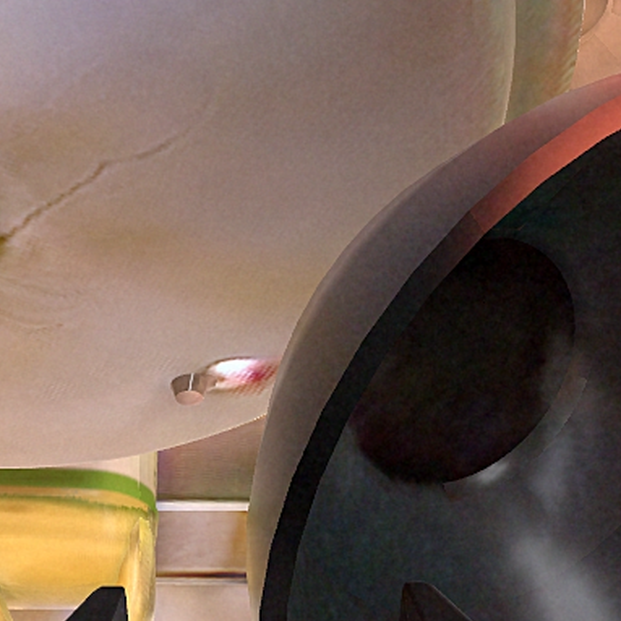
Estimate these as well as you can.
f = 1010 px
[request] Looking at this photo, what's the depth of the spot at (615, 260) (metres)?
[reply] 0.17 metres
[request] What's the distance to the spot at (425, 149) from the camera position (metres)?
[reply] 0.23 metres
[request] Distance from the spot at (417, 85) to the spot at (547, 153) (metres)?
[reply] 0.12 metres
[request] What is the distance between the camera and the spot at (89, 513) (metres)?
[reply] 0.50 metres
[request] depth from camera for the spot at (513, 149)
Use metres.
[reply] 0.10 metres
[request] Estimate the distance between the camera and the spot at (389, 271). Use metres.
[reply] 0.10 metres
